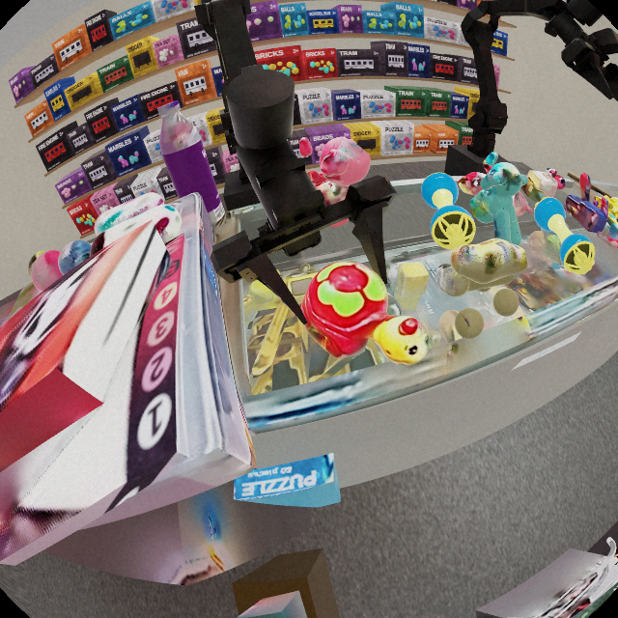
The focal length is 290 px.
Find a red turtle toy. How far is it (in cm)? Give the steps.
Location: (349, 300)
Edge pixels: (314, 276), (404, 365)
Apparent size = √((404 - 314)² + (365 - 276)²) = 127 px
Actual size ≈ 11.1 cm
Depth = focal length · actual size / apparent size = 290 · 11.1 / 127 = 25.3 cm
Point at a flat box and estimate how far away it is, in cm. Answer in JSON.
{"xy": [65, 491], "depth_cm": 10.6}
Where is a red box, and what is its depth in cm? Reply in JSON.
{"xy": [49, 354], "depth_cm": 11.8}
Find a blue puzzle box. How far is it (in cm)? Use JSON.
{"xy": [308, 483], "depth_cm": 23.0}
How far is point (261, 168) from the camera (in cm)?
25.5
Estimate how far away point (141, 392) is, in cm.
15.1
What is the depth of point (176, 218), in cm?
26.7
